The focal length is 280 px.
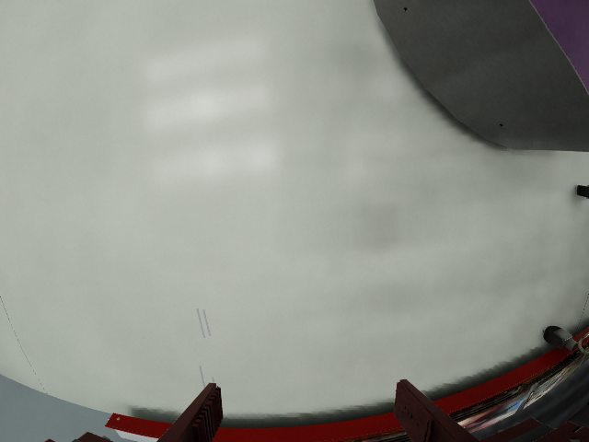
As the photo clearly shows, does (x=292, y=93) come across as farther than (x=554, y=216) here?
No

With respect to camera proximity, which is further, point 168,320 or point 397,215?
point 168,320

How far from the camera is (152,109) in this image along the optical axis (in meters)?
0.409

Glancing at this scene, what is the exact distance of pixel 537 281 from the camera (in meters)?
0.493

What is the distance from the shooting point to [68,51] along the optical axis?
0.371m

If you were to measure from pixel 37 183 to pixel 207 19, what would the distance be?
49.9 cm

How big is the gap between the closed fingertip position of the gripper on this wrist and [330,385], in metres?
0.486

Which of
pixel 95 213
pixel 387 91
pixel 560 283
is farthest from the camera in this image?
pixel 560 283

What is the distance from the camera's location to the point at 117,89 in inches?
15.66

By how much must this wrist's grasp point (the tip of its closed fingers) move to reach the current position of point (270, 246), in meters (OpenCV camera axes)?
(-0.048, -0.054, 0.337)

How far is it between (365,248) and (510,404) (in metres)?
0.508

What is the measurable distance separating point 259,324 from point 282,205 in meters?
0.226

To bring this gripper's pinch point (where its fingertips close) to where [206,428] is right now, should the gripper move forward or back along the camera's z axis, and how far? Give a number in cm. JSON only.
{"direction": "back", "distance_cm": 2.9}

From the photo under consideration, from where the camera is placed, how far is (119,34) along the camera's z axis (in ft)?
1.224

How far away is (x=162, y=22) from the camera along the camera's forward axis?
0.374 m

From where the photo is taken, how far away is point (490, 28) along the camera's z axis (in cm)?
17.5

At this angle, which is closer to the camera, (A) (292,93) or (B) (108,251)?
(A) (292,93)

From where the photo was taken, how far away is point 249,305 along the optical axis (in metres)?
0.483

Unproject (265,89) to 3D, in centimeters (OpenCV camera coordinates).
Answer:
(-4.6, -20.9, 40.8)

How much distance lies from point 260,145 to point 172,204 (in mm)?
180

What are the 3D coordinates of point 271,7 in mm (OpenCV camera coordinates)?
(-38, -362, 376)

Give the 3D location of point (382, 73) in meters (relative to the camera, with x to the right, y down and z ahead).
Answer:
(0.146, -0.246, 0.403)

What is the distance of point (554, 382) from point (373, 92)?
0.821m

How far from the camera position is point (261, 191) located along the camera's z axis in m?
0.442

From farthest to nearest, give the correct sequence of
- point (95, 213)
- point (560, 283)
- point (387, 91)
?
point (560, 283)
point (95, 213)
point (387, 91)

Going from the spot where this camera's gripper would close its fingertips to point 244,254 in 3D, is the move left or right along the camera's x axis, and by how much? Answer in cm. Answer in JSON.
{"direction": "left", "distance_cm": 9.2}

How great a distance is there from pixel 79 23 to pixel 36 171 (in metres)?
0.337
